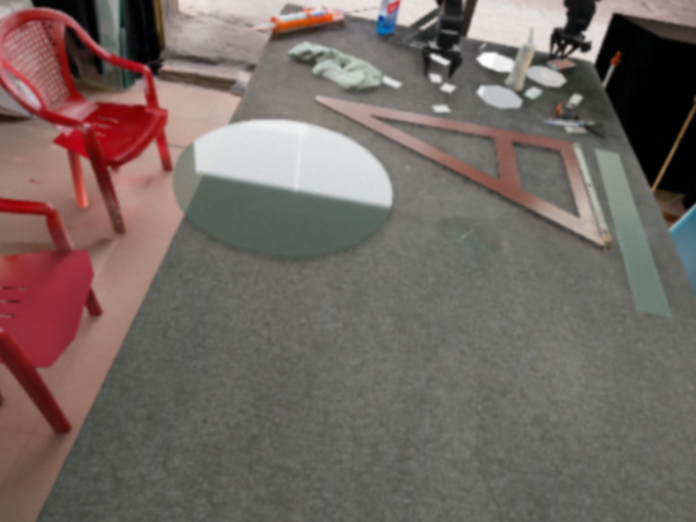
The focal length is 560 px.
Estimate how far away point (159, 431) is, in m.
0.92
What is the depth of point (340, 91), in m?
1.76
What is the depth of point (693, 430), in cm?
108.1
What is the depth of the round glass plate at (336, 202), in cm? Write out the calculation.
Physical size ~ 53.4 cm
Opposite edges: (173, 189), (391, 189)
Size in pixels = 391 - 173 = 218 px
Depth = focal length * physical size / size in pixels = 560 * 53.4 / 218 = 137.2 cm
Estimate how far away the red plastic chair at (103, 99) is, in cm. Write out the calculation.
Physical size ~ 42.6 cm
Opposite edges: (58, 128), (150, 69)
Size in pixels = sqrt((150 - 58)**2 + (128 - 69)**2) = 109 px
Depth = focal length * physical size / size in pixels = 560 * 42.6 / 109 = 218.9 cm
